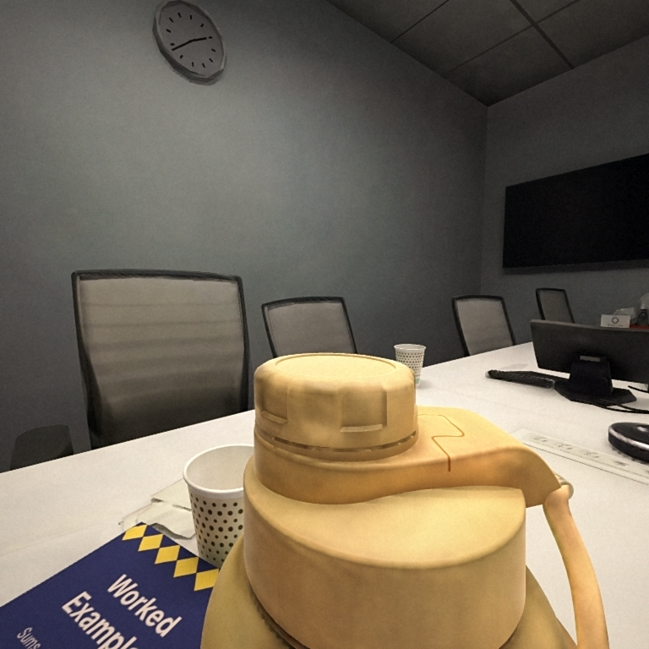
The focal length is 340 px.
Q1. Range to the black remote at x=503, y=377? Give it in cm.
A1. 104.3

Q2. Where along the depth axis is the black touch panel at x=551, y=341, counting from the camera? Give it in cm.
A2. 91.9

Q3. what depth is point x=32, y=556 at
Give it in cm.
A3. 36.4

